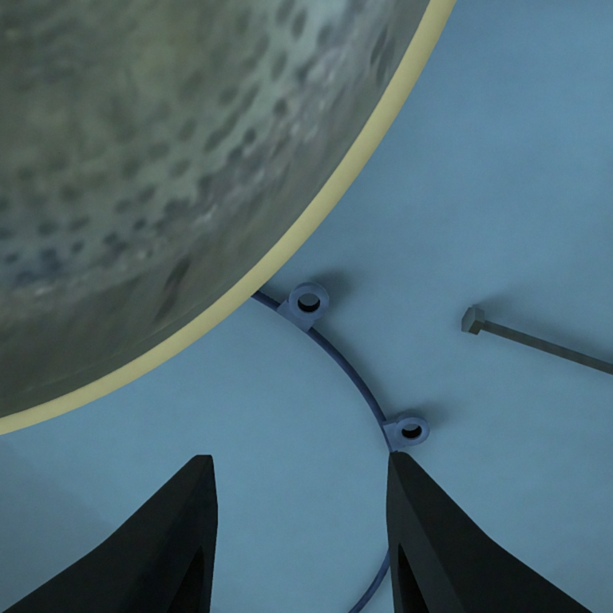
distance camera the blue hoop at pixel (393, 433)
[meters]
around 0.337 m

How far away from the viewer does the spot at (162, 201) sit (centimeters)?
around 22.0 cm

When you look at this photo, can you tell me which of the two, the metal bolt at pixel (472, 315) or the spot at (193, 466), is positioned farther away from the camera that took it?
the metal bolt at pixel (472, 315)

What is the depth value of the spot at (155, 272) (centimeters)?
around 20.5 cm

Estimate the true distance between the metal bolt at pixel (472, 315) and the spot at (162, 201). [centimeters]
around 15.7 cm

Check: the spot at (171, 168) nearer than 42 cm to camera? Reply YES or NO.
YES

